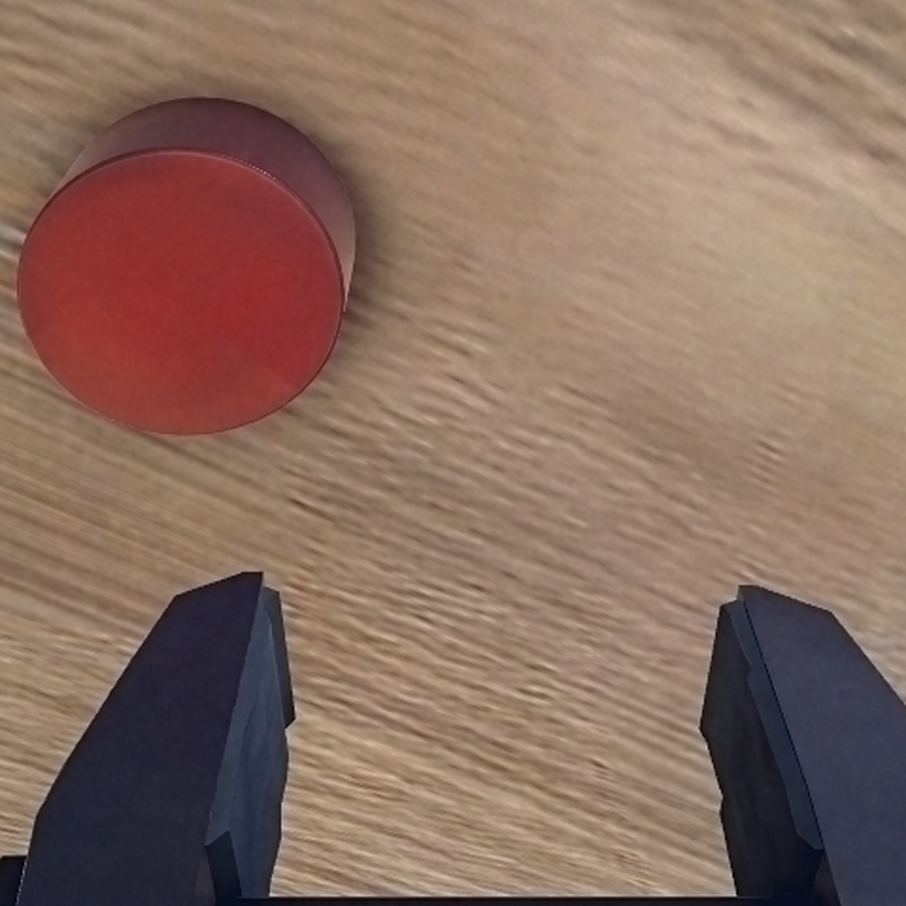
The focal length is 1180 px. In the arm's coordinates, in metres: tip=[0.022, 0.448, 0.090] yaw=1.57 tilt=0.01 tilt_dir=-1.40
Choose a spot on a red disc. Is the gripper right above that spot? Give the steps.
Red disc: pixel (167, 278)
Where the gripper would land: (496, 440)
Offset right in the image ≈ -0.039 m
Offset up in the image ≈ 0.036 m
Image right, in the arm's axes = (cos(yaw), sin(yaw)) = (cos(1.57), sin(1.57)) = (0.001, 1.000)
Image up, in the arm's axes = (-sin(yaw), cos(yaw)) = (-1.000, 0.001)
Move = offset right × image right + offset up × image up = -0.039 × (0.001, 1.000) + 0.036 × (-1.000, 0.001) = (-0.036, -0.039) m
New position = tip + move = (0.022, 0.448) + (-0.036, -0.039) = (-0.014, 0.409) m
Length of the move = √((-0.036)² + (-0.039)²) = 0.053 m
Lined up (within 0.02 m)? 0.053 ≥ 0.02, so no
